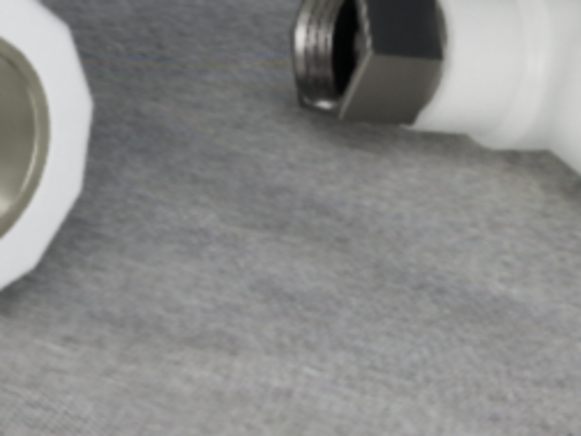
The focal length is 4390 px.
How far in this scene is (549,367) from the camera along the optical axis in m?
0.618

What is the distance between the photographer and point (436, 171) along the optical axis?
2.256 ft

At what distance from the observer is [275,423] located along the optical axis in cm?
57.1

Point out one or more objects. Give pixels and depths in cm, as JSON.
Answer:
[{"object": "white tee pipe", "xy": [563, 63], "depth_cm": 69.4}]

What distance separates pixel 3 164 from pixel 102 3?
14.9 cm

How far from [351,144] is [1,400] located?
0.147 meters

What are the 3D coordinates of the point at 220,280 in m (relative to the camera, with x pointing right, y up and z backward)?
(-0.010, -0.009, -0.616)

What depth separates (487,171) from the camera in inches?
27.34

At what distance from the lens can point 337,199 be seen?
2.173 feet

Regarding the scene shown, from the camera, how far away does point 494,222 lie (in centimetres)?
67.2

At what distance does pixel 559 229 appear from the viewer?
67.7cm

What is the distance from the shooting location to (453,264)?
64.9 centimetres

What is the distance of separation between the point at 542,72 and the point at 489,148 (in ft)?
0.064

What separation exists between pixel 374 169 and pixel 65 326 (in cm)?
10.8

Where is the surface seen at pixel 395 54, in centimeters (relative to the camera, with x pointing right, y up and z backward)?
(1.6, 2.5, -68.1)
